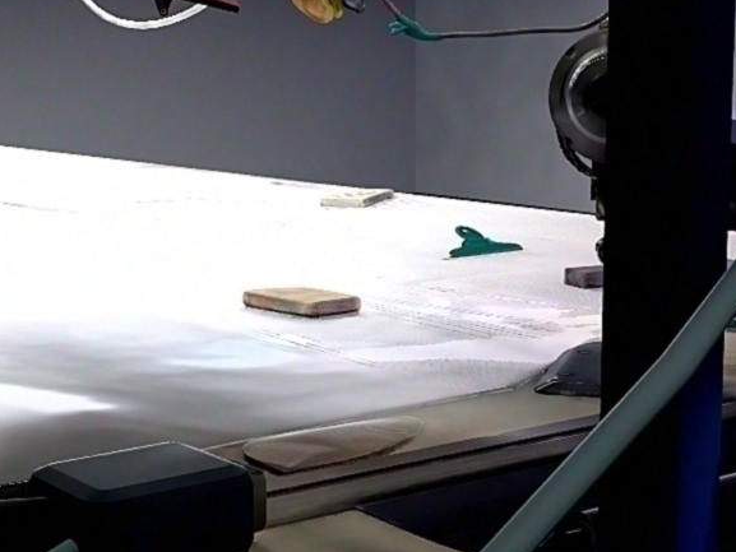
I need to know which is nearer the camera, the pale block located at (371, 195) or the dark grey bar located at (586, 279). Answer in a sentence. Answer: The dark grey bar is closer to the camera.
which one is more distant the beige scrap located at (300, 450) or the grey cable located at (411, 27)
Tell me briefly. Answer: The grey cable.
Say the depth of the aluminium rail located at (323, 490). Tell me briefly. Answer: About 3.1 ft from the camera.
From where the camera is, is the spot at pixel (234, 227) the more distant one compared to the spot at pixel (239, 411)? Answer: yes
